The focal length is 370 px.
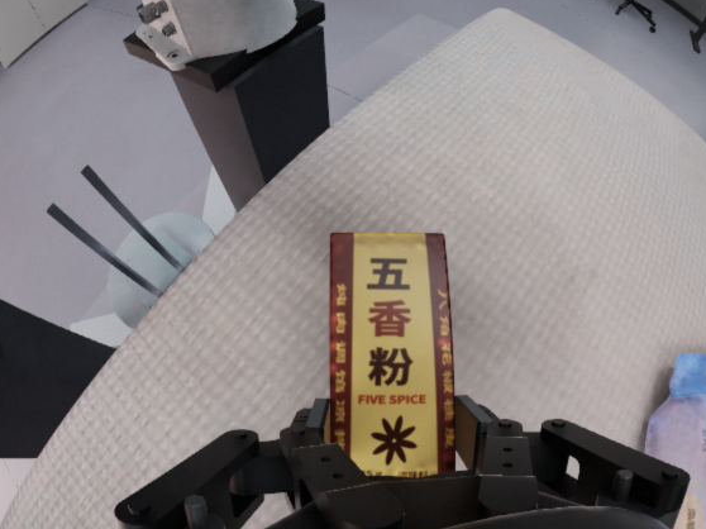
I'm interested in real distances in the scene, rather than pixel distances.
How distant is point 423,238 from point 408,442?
3.70 inches

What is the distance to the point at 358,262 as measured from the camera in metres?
0.17

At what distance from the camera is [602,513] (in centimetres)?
2.6

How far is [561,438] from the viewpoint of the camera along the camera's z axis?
92mm

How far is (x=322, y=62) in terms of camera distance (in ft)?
1.36

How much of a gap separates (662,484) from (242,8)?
41.4cm

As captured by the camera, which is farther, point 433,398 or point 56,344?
point 56,344

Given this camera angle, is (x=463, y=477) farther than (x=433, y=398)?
No

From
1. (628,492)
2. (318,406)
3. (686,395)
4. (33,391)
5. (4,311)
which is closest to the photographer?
(628,492)

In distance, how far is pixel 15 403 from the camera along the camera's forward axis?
25.3 centimetres

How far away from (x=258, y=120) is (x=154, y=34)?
18.1 centimetres

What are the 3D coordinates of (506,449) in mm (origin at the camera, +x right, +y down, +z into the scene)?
(40, 48, 82)

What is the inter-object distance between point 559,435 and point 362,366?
0.09m

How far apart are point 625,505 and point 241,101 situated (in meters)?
0.41

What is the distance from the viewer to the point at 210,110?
40.1 centimetres

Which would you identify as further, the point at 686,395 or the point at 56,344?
the point at 56,344

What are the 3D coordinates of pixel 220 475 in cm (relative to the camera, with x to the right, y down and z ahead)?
(-3.4, 5.4, 7.9)

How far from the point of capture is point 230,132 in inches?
16.38

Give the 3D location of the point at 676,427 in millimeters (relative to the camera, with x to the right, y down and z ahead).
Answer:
(214, 106, 158)

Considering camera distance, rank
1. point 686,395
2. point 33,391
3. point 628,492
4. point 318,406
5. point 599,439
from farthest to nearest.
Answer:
point 33,391 > point 686,395 > point 318,406 > point 599,439 > point 628,492

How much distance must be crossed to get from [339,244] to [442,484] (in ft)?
0.39

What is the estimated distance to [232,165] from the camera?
0.51m

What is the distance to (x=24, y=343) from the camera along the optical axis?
0.974ft
